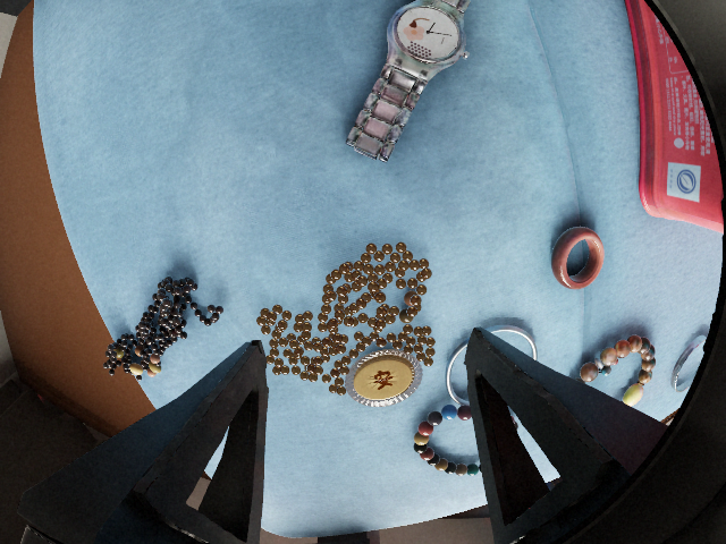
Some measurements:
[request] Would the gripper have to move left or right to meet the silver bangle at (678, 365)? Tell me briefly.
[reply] Right!
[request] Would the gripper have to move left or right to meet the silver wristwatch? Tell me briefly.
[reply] Right!
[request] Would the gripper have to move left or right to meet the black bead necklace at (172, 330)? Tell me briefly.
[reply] Left!
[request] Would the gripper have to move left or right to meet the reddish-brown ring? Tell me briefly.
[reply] Right!
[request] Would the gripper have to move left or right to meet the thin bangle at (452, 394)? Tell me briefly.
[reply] Right!
